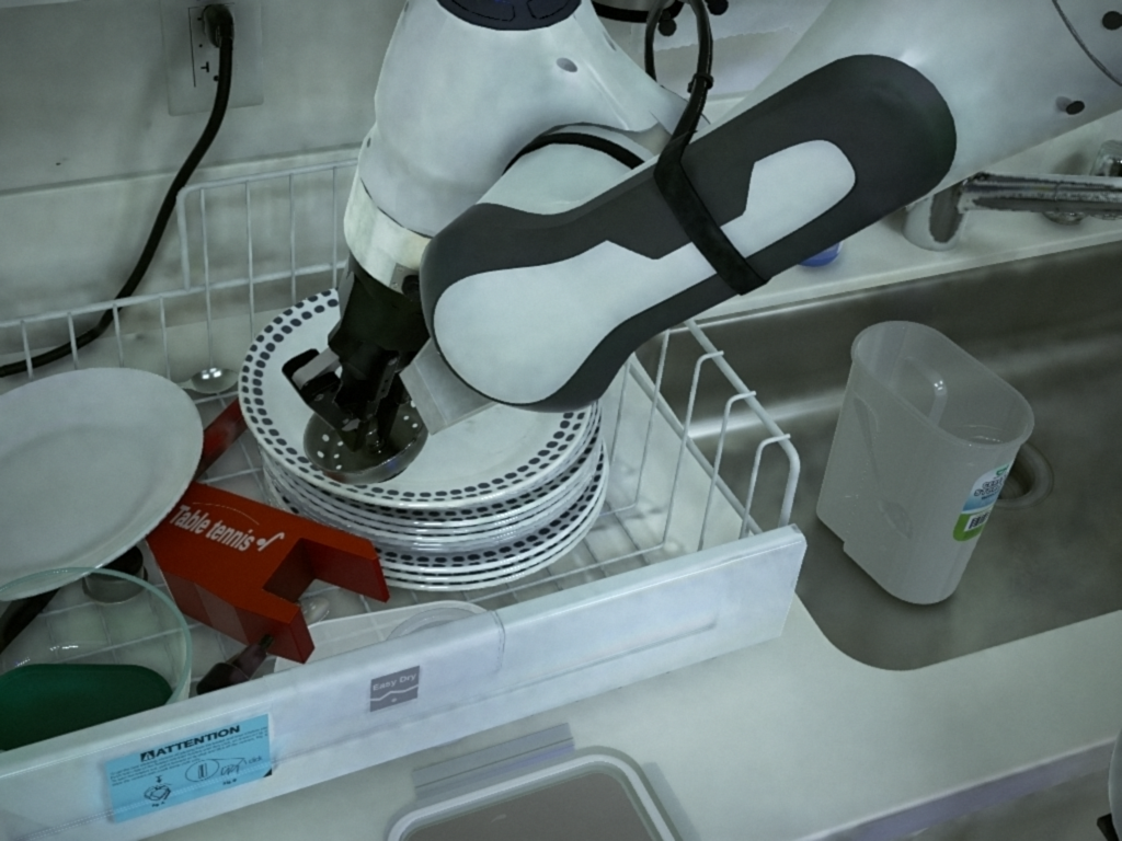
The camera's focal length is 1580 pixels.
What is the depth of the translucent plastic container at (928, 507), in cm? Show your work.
Actual span ≈ 21.3 cm
Opposite edges: (856, 563), (961, 348)
Span in pixels = √((961 - 856)² + (563 - 348)²) = 239 px
Depth = focal length × actual span / span in pixels = 1580 × 21.3 / 239 = 140.8 cm
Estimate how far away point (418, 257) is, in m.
0.789
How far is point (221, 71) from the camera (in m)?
1.126
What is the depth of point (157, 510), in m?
1.077
